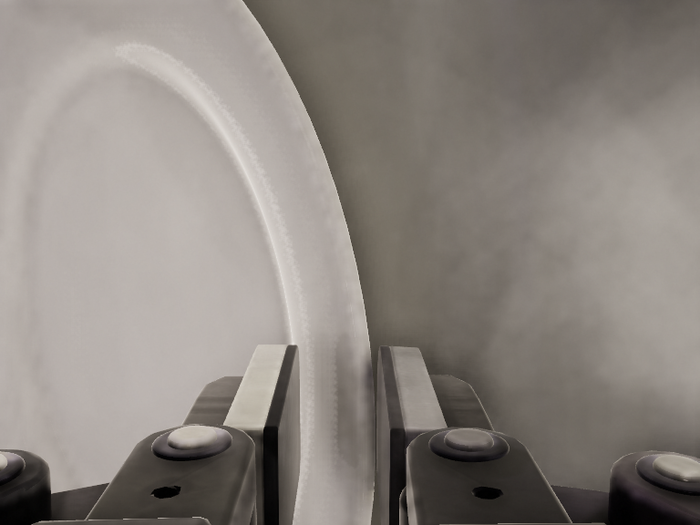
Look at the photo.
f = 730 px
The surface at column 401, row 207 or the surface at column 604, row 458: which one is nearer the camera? surface at column 604, row 458
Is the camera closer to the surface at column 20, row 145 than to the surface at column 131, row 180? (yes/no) no
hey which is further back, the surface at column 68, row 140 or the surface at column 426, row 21 surface at column 68, row 140
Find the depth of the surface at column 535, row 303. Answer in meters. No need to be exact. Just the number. 0.11
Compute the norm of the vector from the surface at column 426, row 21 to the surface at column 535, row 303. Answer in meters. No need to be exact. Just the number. 0.05
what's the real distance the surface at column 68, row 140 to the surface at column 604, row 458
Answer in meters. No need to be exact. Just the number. 0.16
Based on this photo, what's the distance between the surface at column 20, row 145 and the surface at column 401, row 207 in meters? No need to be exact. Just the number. 0.13
